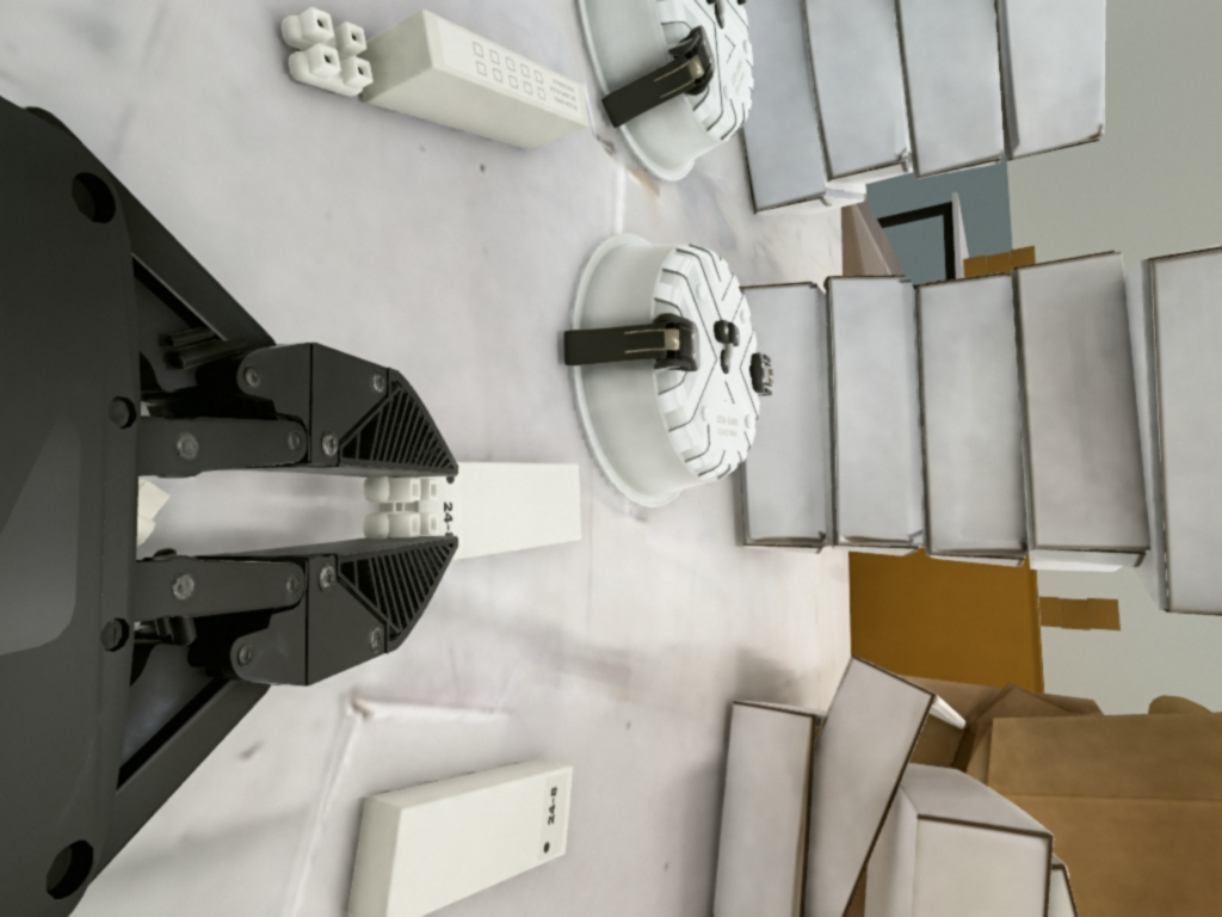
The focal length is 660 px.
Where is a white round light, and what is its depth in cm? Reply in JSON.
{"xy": [683, 392], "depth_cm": 32.6}
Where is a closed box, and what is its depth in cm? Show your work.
Position in the image: (1092, 466)
Edges: (1065, 259), (1091, 570)
Size in pixels = √((1091 − 1065)² + (570 − 259)²) = 312 px
Physical size ≈ 21.3 cm
Depth = focal length × physical size ÷ size in pixels = 660 × 21.3 ÷ 312 = 45.1 cm
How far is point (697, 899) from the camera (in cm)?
42.3
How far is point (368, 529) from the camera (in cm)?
18.5
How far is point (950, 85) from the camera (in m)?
0.500
